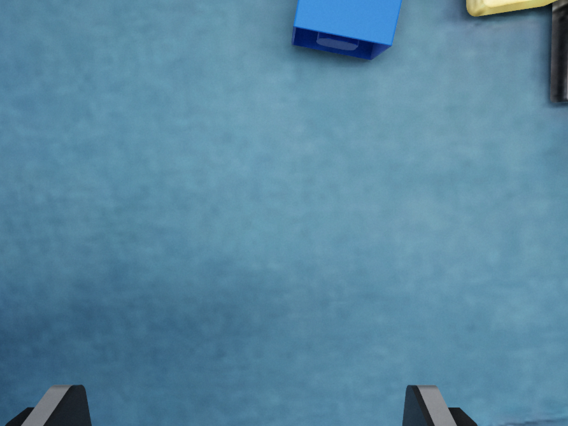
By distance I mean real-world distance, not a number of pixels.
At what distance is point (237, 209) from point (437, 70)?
0.192m

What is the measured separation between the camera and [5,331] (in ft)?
1.210

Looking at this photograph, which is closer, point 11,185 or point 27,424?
point 27,424

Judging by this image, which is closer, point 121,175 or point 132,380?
point 121,175

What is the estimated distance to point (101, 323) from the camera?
0.367m

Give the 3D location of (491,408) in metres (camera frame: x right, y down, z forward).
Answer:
(0.191, 0.179, 0.386)

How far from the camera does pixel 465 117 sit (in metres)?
0.329

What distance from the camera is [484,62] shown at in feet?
1.050

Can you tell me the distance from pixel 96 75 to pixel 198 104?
0.266ft

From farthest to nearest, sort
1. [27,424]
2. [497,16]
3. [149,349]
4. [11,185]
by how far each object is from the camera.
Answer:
[149,349] > [11,185] > [497,16] > [27,424]

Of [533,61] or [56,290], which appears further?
[56,290]

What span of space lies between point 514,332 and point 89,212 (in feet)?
1.247

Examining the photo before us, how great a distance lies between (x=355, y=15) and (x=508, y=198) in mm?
199

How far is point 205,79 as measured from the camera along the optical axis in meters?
0.323

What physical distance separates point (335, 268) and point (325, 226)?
0.038 meters

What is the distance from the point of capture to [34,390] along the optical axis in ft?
1.252

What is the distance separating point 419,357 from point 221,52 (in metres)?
0.309

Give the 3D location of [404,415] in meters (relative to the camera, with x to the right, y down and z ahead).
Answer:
(0.033, 0.055, 0.114)

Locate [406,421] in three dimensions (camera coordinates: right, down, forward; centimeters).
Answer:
(3.3, 5.5, 11.2)

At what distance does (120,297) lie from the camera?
0.362 metres

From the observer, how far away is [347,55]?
316 mm

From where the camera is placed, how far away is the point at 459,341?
0.372 meters

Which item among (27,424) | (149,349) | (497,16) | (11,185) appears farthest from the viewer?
(149,349)
